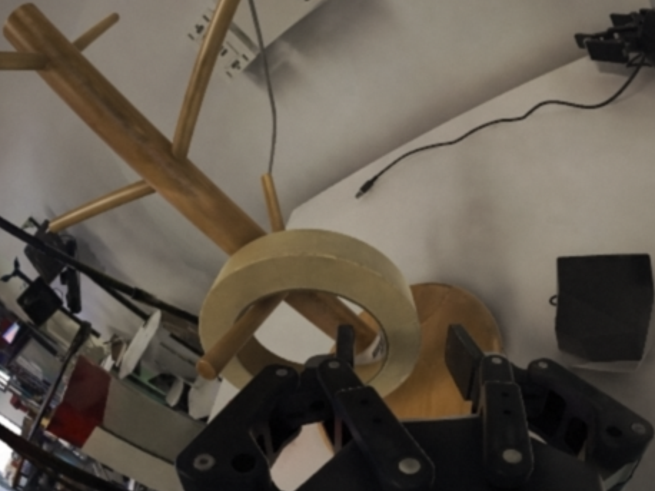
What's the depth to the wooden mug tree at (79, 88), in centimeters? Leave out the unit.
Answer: 12.1
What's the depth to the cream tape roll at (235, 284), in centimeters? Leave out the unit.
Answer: 15.1
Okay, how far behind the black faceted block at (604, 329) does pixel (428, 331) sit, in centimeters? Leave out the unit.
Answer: 12.5
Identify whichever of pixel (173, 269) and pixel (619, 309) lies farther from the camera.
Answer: pixel (173, 269)
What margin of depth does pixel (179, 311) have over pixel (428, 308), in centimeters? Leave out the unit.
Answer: 58.2
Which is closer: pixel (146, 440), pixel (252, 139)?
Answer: pixel (252, 139)
